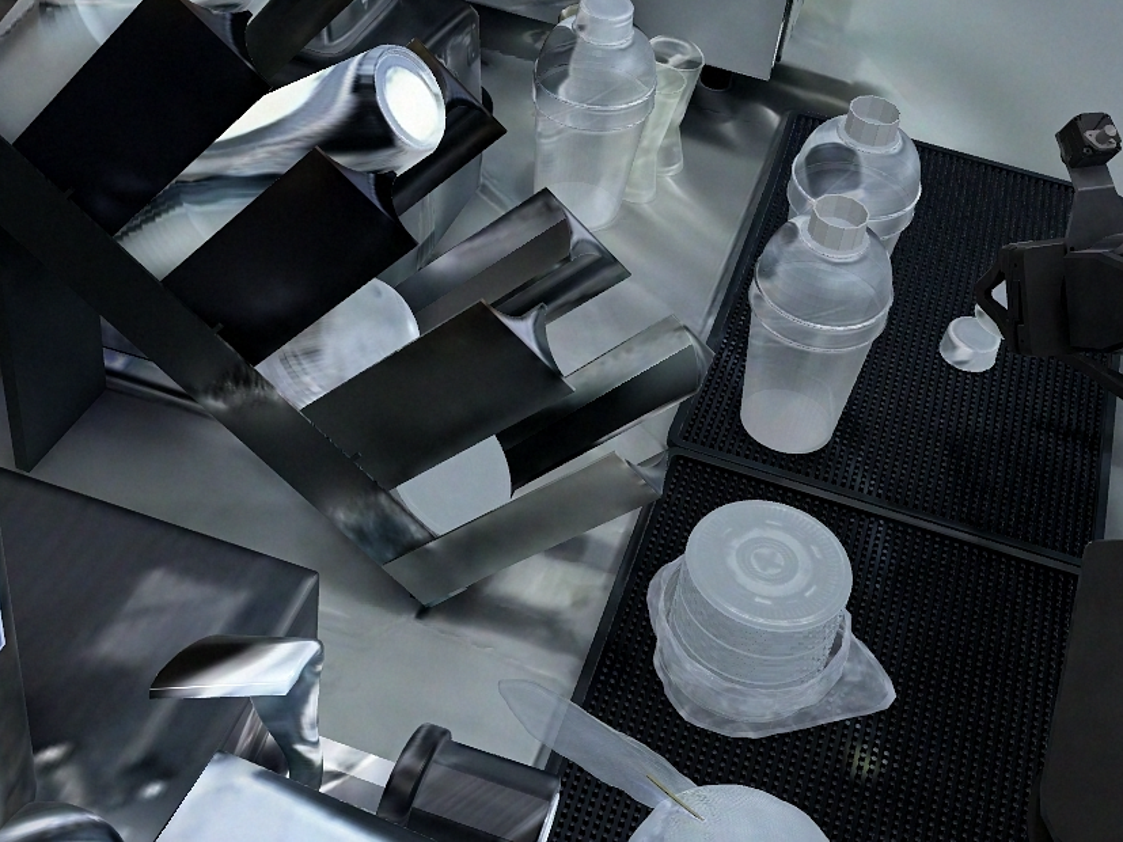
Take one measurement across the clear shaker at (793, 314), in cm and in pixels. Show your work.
Real size: about 8.8 cm
Edges: (748, 292), (868, 350)
Size in the image = sqrt((868 - 748)^2 + (350 - 292)^2) = 133 px
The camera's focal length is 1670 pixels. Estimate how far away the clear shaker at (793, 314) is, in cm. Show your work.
Depth = focal length * real size / size in the image = 1670 * 8.8 / 133 = 110.5 cm
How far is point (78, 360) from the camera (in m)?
1.09
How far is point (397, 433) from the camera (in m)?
0.94
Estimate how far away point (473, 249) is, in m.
0.98
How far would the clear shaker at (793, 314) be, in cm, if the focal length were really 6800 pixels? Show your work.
Depth = focal length * real size / size in the image = 6800 * 8.8 / 133 = 449.9 cm
